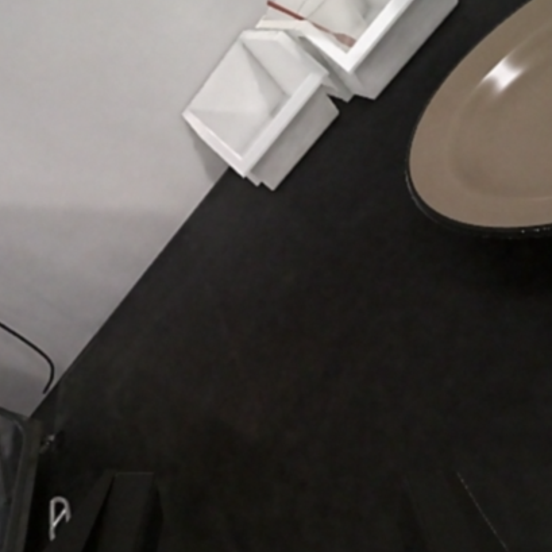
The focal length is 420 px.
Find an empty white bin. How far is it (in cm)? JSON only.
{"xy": [262, 85], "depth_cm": 70.3}
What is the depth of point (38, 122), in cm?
64.5
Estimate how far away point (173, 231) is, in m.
0.804
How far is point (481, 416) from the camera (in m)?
0.264
